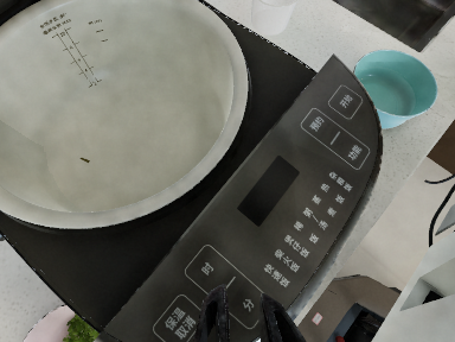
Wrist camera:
(1) How much further along its pointing direction must the tool tip go to reach the level of the inner pot at pixel (62,122)? No need to be exact. Write numbers in words.
Solution: twenty-three centimetres
(2) How big is the sideways gap from the hand to the inner pot at pixel (62,122), and which way? No need to be exact. Write numbers in words.
Solution: nineteen centimetres to the left
(3) Along the tool's pointing axis, how far past the tip is the spot at pixel (89,56)? No need to be exact. Write numbers in words.
Solution: twenty-five centimetres
(4) What translation, sideways and vertical only, points the jaws at the spot at pixel (89,56)? No need to be exact. Write numbers in words.
Solution: fifteen centimetres to the left, eleven centimetres up
(5) side-to-side offset of the spot at pixel (453,339) from fingertips
No need to be exact. Write numbers in words.
Solution: eleven centimetres to the right
(6) Compute the depth of the spot at pixel (453,339) in camera coordinates. No need to be exact. Write numbers in words.
Solution: twelve centimetres
